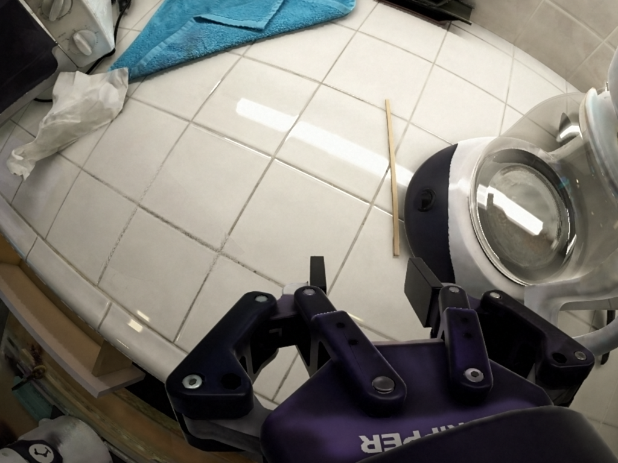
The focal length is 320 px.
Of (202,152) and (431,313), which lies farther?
(202,152)

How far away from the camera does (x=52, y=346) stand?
332 mm

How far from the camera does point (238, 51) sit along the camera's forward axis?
0.355 metres

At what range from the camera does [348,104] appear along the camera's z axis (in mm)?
336

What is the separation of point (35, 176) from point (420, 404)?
0.495m

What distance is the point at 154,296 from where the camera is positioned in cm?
28.8

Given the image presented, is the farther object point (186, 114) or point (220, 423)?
point (186, 114)

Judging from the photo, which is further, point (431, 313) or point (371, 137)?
point (371, 137)

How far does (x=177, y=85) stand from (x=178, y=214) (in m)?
0.172

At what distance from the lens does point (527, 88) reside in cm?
35.1

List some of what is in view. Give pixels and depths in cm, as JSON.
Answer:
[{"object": "white crumpled paper towel", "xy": [73, 101], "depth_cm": 31.4}, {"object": "wooden chopstick", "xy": [390, 128], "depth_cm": 32.5}]

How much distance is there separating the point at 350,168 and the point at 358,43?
0.609 feet

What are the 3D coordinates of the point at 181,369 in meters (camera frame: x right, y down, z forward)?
(-0.035, 0.038, 0.077)

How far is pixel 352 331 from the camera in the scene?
3.57 inches

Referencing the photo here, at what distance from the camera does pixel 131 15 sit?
0.384m

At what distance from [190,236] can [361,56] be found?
296 millimetres

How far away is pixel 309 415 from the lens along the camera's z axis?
0.067 metres

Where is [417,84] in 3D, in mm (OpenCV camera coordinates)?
(134, -181, 344)
